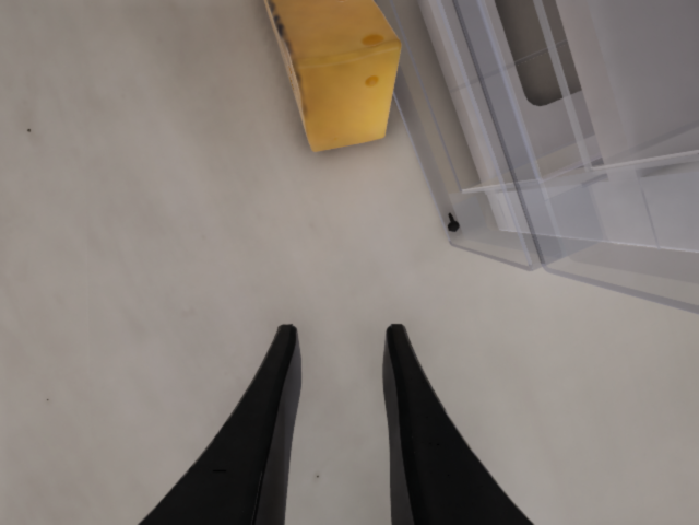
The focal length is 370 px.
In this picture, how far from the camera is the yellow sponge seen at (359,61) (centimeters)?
11.1
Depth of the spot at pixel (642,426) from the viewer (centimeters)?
18.3
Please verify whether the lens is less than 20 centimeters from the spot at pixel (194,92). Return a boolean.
true
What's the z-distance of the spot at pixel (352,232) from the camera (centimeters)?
16.3
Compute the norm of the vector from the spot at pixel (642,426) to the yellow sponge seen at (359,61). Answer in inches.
8.4
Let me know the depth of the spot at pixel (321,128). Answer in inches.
5.5
